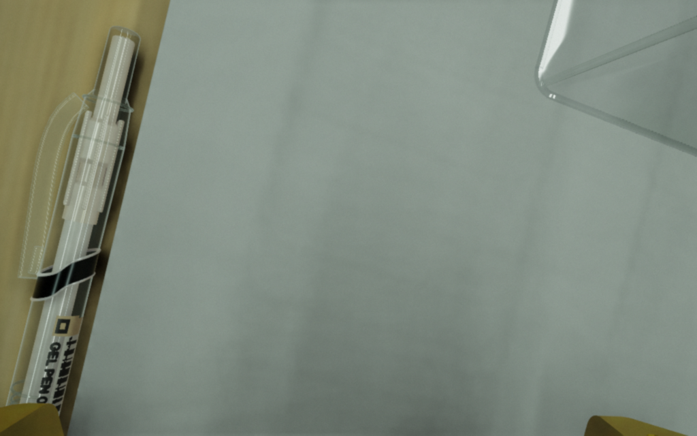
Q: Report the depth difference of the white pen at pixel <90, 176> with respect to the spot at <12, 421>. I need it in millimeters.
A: 29
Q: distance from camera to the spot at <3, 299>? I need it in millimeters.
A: 114
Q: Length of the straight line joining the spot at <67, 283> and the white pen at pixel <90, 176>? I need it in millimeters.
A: 23
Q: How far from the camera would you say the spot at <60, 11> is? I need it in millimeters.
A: 116
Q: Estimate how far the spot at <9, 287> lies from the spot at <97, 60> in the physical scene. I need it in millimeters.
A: 56
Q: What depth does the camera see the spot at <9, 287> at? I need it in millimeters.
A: 115
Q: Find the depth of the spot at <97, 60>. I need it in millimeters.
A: 118
